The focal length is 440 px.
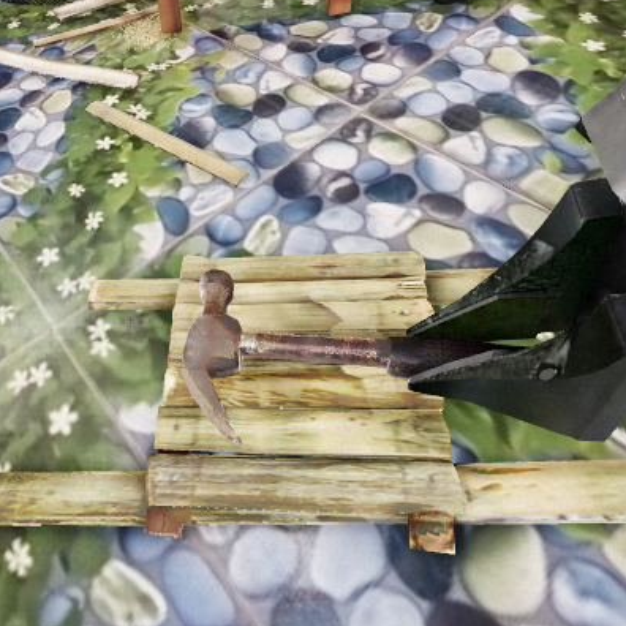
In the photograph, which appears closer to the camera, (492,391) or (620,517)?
(492,391)

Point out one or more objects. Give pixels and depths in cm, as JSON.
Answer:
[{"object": "hammer", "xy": [222, 331], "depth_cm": 26.7}, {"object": "long pale stick", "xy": [131, 79], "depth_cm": 50.7}, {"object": "pale yellow strip", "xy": [196, 154], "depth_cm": 44.3}]

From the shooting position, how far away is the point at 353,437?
0.297 metres

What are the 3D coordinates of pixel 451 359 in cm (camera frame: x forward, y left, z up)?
(27.1, -6.7, -2.5)

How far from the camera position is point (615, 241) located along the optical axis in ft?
0.665

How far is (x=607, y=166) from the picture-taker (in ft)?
0.505

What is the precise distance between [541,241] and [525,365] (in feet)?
0.181

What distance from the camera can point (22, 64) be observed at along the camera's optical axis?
51.6cm

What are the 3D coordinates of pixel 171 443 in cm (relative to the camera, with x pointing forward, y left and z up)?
(28.2, 9.9, -8.8)

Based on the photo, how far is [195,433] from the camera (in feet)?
0.935

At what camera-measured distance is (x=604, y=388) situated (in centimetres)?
19.7

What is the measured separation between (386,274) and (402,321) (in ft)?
0.152

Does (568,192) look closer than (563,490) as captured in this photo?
Yes

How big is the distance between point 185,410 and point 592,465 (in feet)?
0.814

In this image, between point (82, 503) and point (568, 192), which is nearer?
point (568, 192)

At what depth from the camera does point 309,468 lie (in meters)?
0.290

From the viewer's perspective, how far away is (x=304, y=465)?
0.955 feet

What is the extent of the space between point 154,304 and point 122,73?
368 mm
